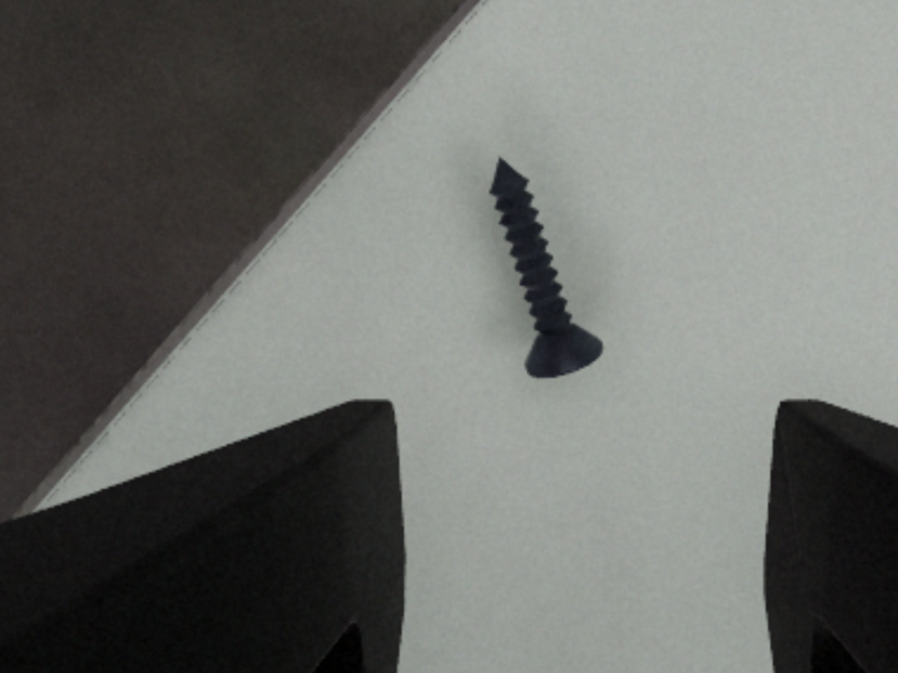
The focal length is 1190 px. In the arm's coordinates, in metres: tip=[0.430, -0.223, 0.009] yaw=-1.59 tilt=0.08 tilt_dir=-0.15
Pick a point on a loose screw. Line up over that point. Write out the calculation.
Loose screw: pixel (573, 353)
Where the gripper would land: (579, 332)
Error right in the picture ≈ -0.001 m
Error up in the picture ≈ -0.001 m
Picture right, in the arm's axes = (cos(yaw), sin(yaw)) = (cos(-1.59), sin(-1.59)) = (-0.019, -1.000)
Picture up, in the arm's axes = (-sin(yaw), cos(yaw)) = (1.000, -0.019)
Move = error right * picture right + error up * picture up = -0.001 * (-0.019, -1.000) + (-0.001) * (1.000, -0.019) = (-0.001, 0.001) m
Goal = tip + move = (0.430, -0.223) + (-0.001, 0.001) = (0.429, -0.222) m
Distance to move = sqrt((-0.001)^2 + 0.001^2) = 0.001 m
Lined up to begin with (within 0.02 m)? 0.001 < 0.02, so yes
